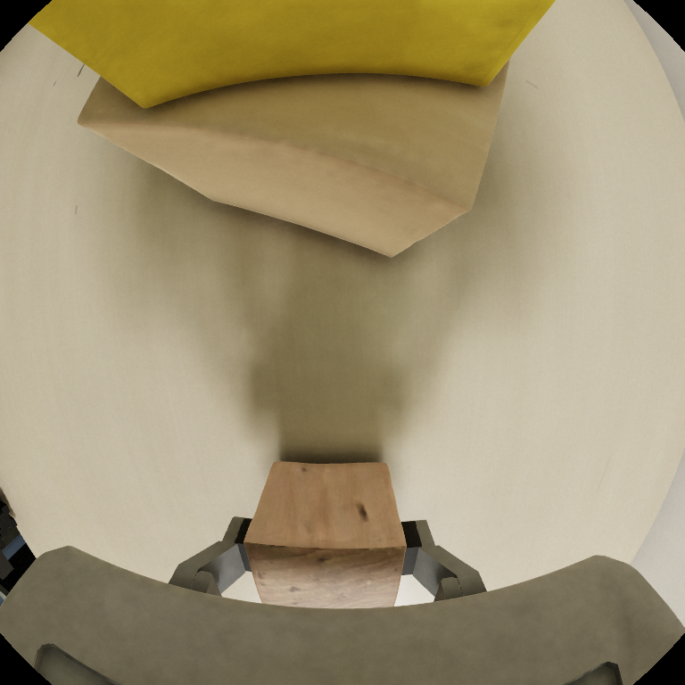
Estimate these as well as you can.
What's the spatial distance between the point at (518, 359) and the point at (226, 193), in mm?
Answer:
Approx. 137 mm
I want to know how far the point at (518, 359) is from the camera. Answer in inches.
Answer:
Approx. 4.9 in
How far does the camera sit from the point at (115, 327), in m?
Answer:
Approx. 0.125 m
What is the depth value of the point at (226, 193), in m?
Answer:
Approx. 0.091 m
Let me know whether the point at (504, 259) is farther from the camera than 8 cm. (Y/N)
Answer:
Y
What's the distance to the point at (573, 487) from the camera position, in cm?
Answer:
Approx. 14.0 cm
